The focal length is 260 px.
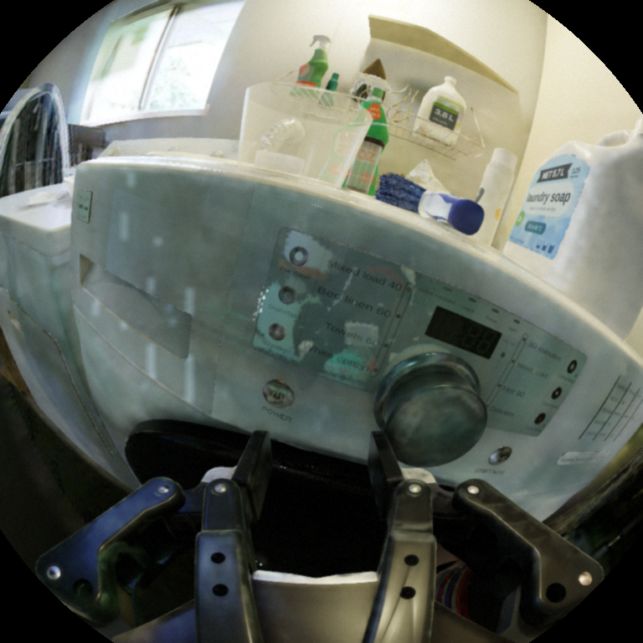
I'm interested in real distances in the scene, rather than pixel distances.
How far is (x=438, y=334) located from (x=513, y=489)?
0.171m

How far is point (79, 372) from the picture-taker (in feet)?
1.004

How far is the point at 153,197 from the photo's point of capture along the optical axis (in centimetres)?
12.5

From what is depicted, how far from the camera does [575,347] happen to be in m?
0.105

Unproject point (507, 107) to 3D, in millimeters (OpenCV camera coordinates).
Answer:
(765, -878, 629)

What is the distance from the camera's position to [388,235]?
0.108 metres

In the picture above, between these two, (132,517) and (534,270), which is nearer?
(132,517)

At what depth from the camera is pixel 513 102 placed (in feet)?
1.991

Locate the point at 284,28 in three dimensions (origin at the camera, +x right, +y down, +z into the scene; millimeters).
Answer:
(-165, -1300, 632)

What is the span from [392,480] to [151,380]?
18.0 cm

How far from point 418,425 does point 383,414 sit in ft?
0.107

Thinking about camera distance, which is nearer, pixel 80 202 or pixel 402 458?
pixel 402 458

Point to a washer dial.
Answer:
[426,434]

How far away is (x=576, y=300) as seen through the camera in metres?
0.172

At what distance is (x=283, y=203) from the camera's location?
11.2 cm

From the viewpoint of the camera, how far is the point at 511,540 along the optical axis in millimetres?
39

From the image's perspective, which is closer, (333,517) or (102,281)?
(333,517)

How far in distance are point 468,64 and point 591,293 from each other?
43.73 inches
